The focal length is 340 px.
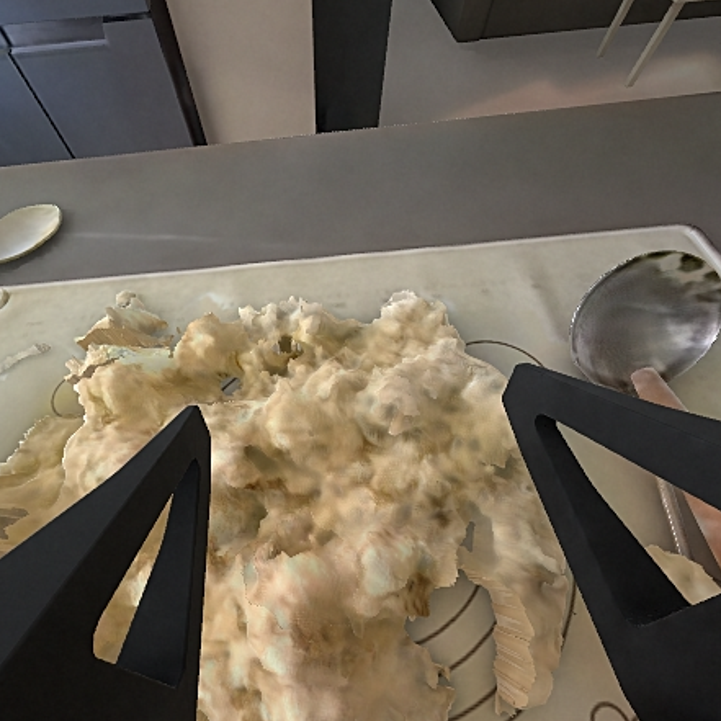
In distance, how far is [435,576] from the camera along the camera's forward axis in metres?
0.18

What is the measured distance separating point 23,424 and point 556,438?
0.35m

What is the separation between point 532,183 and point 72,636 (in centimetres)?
50.9

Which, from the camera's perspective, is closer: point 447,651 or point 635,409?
point 635,409

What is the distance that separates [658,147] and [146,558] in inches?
25.66

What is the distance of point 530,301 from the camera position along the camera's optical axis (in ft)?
1.13

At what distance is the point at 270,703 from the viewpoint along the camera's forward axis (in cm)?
13.0

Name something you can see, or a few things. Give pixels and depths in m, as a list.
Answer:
- steel ladle [610,327]: 0.311 m
- white spoon [20,224]: 0.348 m

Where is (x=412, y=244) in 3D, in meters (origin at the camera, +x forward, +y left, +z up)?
(0.378, -0.043, 0.105)

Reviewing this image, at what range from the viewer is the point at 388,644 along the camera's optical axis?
17.1 centimetres

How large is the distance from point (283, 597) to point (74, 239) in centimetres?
41.3

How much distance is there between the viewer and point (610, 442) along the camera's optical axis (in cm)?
7.5

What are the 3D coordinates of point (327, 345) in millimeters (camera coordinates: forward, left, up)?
(269, 31, 5)

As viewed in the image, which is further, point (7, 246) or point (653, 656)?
point (7, 246)

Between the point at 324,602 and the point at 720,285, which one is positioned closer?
the point at 324,602

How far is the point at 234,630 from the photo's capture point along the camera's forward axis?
0.483 ft

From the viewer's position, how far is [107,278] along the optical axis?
31.6cm

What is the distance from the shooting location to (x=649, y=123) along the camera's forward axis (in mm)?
523
